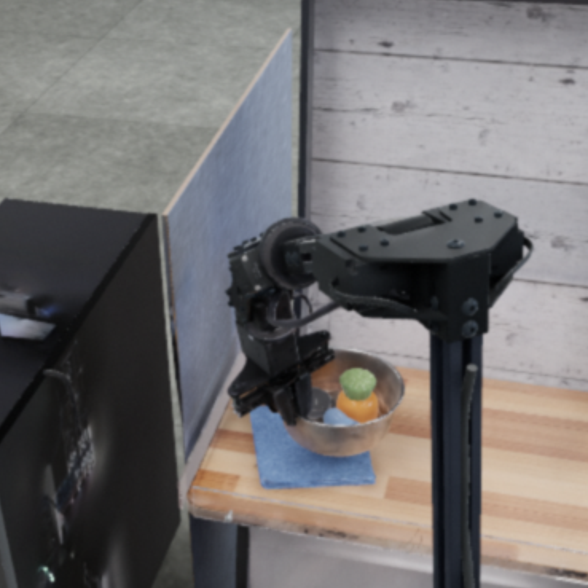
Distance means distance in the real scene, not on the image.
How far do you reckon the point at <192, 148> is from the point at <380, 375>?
Estimated: 188.1 cm.
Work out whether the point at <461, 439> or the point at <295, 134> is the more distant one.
I'd go with the point at <295, 134>.
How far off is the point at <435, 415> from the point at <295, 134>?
That's roughly 233.0 cm.
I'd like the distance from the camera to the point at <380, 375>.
Somewhere near 99.8 cm.
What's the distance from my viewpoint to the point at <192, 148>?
The point at <192, 148> sits about 279.4 cm away.
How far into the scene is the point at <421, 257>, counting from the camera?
Close to 53.5 cm.
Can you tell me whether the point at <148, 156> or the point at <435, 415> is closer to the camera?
Looks like the point at <435, 415>.
